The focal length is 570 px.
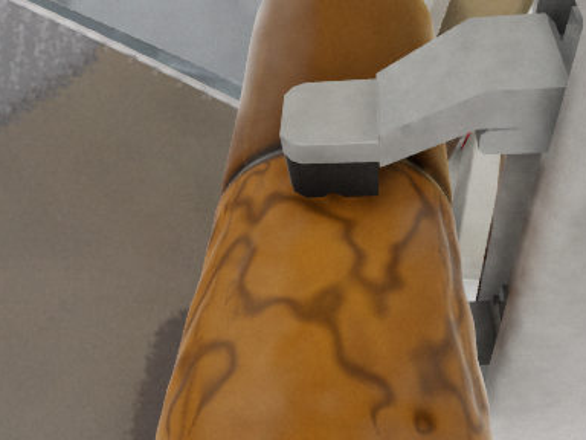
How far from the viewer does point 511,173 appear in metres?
0.130

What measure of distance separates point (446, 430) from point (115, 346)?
0.146 m

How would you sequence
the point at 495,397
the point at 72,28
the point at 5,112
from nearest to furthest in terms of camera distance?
the point at 495,397 < the point at 5,112 < the point at 72,28

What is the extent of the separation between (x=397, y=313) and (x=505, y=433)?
4.20 inches

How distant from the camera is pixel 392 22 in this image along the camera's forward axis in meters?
0.155

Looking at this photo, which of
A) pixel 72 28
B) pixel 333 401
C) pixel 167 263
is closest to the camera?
pixel 333 401

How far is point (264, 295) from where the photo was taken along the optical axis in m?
0.099

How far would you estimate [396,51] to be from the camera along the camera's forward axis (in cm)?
14.7

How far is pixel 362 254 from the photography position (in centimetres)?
10.3

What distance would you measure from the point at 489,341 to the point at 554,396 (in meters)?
0.022

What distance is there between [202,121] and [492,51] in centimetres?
22.8

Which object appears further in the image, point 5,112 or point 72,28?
point 72,28

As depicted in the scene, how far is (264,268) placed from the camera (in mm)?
103

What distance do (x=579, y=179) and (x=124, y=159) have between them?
0.217 m

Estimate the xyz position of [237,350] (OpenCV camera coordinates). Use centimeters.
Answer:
(-0.9, 2.1, 9.4)

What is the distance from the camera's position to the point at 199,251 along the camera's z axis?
245mm

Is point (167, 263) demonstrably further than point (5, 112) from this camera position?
No

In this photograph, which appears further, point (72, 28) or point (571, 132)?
point (72, 28)

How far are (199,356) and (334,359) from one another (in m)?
0.025

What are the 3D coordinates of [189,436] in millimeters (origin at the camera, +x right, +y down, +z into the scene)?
(-16, 33, 89)

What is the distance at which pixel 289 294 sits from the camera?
0.097 m

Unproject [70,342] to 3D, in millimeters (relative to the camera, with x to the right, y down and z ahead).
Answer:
(-76, 42, 200)

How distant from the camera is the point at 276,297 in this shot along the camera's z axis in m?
0.098
